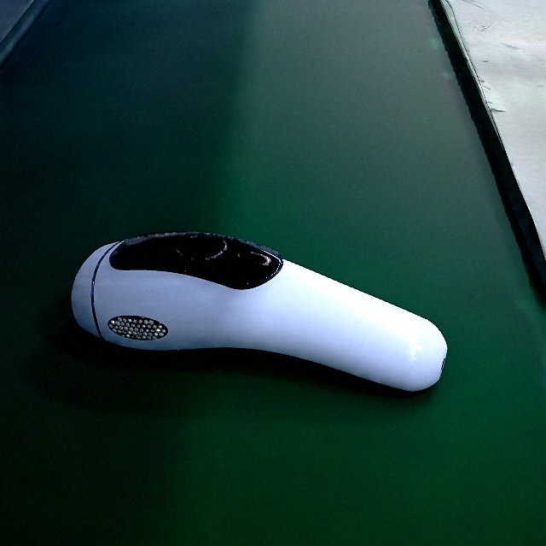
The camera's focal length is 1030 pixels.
Let me know how far beyond the white handheld appliance seen at 157,272 the surface at 373,7 sits along the viewing direction. In cm, please. Answer in JSON. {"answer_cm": 57.4}
Please tell me the depth of the surface at 226,254 as seen from the camera. In cm, please. Answer in JSON. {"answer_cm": 51.9}
Determine whether the surface at 499,537 is located at a distance greater than 19 cm from the camera. Answer in JSON. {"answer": true}
How far does the surface at 128,316 sit from the white handheld appliance seen at 157,272, in cm? Answer in JSON. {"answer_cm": 2.6}
How far is the surface at 128,316 from where the picture was taken, in cm? Answer in JSON. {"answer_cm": 51.5}
